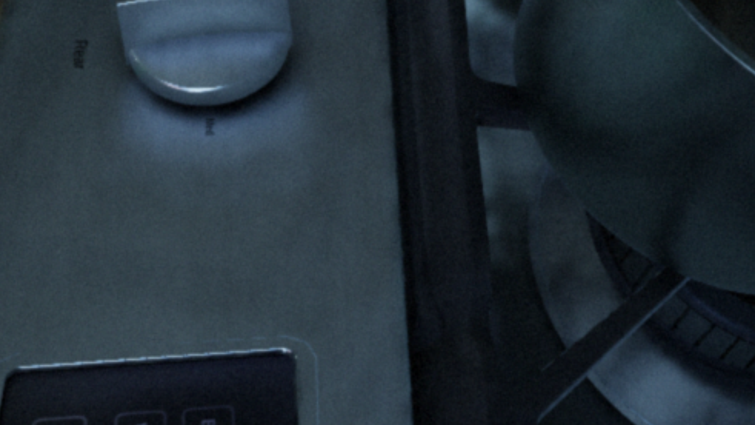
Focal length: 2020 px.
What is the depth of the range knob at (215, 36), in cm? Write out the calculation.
True size ~ 5.3 cm
Opposite edges: (121, 36), (292, 36)
Size in the image = 292 - 121 = 171 px
Depth = focal length * true size / size in the image = 2020 * 5.3 / 171 = 62.6 cm
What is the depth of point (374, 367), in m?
0.591
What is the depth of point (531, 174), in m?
0.752
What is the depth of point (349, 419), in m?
0.580
